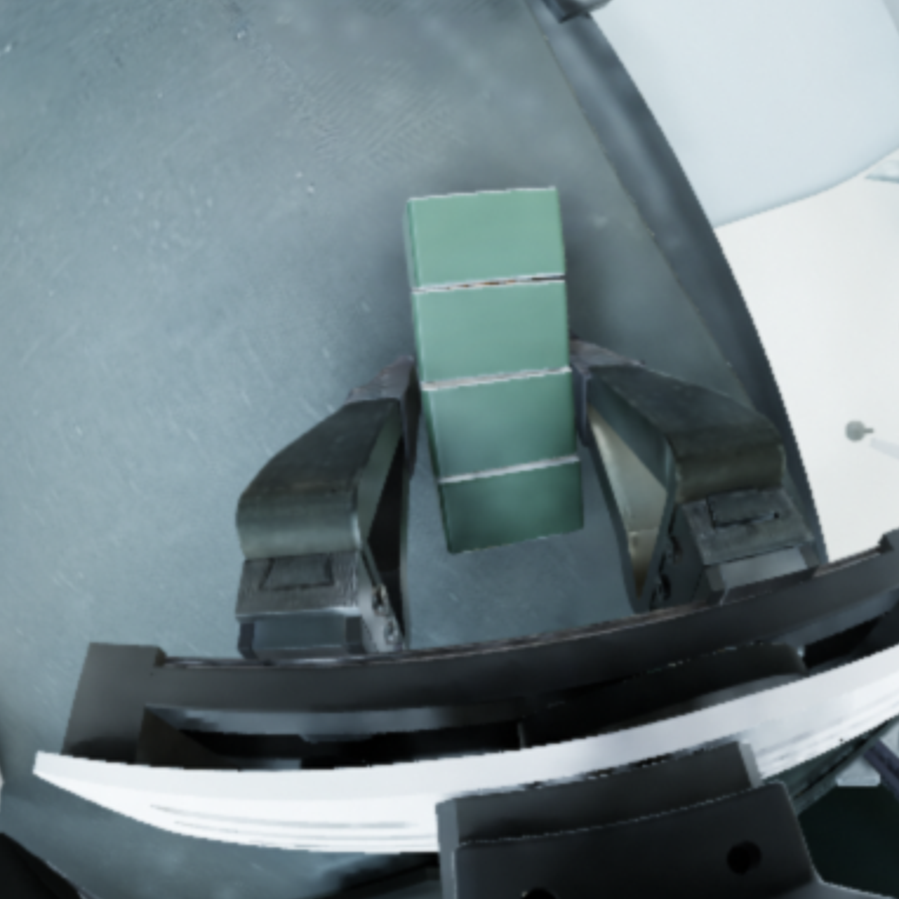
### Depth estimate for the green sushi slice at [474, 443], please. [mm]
127mm

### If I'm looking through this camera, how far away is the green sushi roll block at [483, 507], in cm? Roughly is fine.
13cm

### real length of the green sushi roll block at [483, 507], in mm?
36mm

